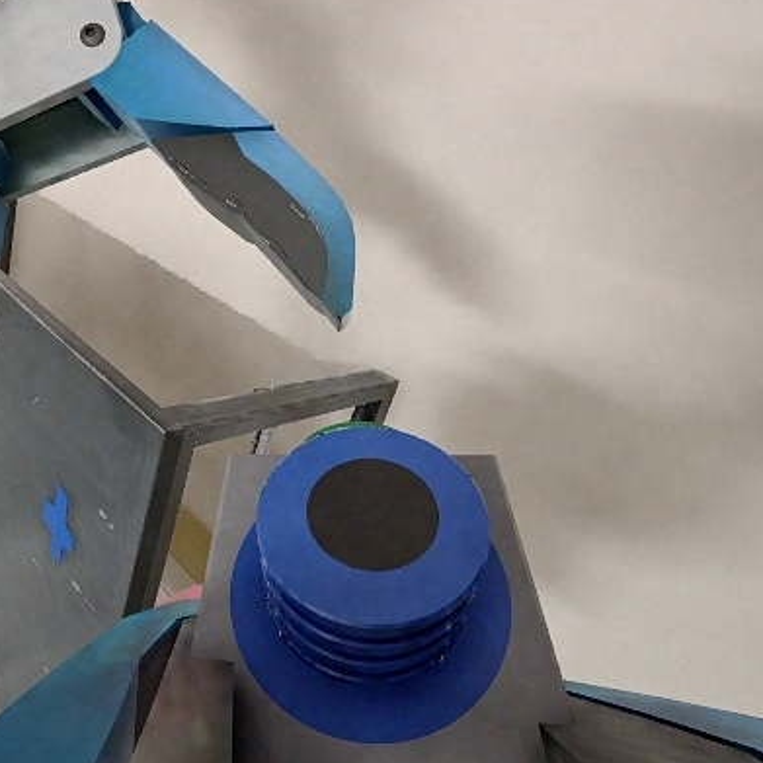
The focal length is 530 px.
The width across the blue ribbed cylinder at (x=352, y=541) works out to 39mm.
The camera sees the blue ribbed cylinder at (x=352, y=541) at a depth of 91mm.
